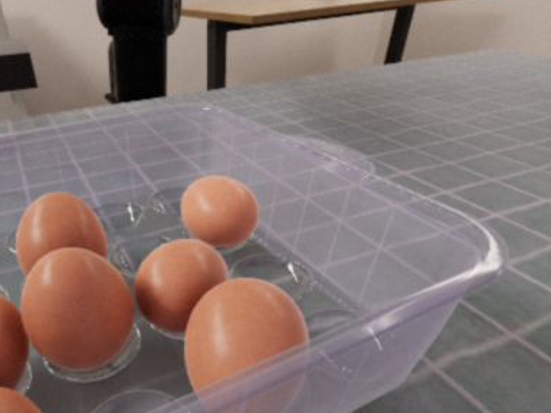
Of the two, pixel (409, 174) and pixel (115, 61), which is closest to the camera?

Pixel (409, 174)

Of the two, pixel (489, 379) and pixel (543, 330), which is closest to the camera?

Pixel (489, 379)

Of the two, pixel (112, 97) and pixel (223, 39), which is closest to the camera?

Pixel (112, 97)

